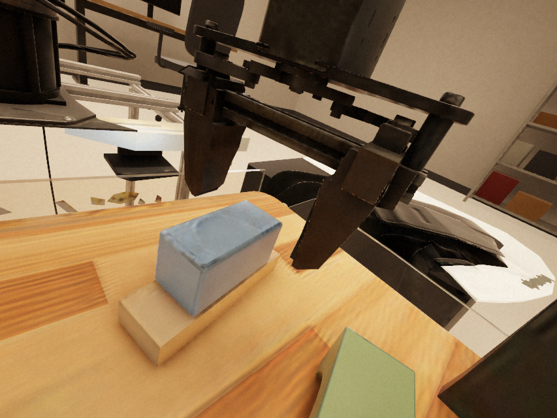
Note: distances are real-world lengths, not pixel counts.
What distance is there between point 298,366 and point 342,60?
0.414 ft

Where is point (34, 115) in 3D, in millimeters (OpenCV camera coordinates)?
(-198, -76, 190)

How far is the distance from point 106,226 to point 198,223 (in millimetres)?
82

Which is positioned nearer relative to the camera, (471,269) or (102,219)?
(102,219)

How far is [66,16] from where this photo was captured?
17.2cm

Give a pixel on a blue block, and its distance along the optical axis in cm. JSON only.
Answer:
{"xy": [196, 277], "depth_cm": 9.5}

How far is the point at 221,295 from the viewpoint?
4.66 inches

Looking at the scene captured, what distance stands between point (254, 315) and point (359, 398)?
6.3 centimetres

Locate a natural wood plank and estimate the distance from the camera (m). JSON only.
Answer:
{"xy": [158, 308], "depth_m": 0.104}

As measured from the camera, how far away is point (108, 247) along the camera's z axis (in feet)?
0.457

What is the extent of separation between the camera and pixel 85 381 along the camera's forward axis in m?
0.086

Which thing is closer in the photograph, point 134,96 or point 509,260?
point 134,96

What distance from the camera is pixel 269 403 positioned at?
10.2 cm

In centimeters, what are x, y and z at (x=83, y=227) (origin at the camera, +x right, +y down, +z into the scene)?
(-12.0, 1.1, 14.6)

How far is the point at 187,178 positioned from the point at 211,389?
0.294 feet

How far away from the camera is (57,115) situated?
0.667ft

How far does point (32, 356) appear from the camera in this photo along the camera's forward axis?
0.283ft

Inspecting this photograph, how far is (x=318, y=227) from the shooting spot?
87 mm

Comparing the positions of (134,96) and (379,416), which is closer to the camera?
(379,416)
